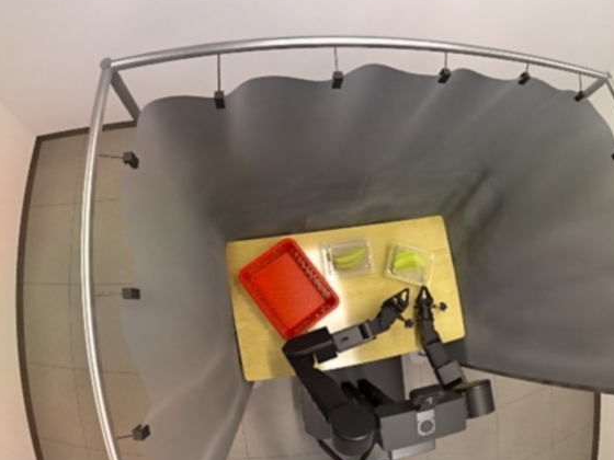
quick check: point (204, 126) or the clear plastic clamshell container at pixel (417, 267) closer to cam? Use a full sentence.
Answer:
Between point (204, 126) and the clear plastic clamshell container at pixel (417, 267), the lens is nearest to point (204, 126).
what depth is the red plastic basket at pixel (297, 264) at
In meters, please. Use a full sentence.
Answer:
The red plastic basket at pixel (297, 264) lies at roughly 1.427 metres from the camera.
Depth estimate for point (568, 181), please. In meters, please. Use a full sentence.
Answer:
Point (568, 181) sits 0.725 metres from the camera.
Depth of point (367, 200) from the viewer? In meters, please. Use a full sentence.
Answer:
Point (367, 200) has a depth from the camera of 1.256 metres.
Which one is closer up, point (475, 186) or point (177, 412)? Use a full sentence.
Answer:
Comparing point (475, 186) with point (177, 412), the nearer to the camera is point (177, 412).
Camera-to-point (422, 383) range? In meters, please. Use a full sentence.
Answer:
Point (422, 383) has a depth from the camera of 2.042 metres.
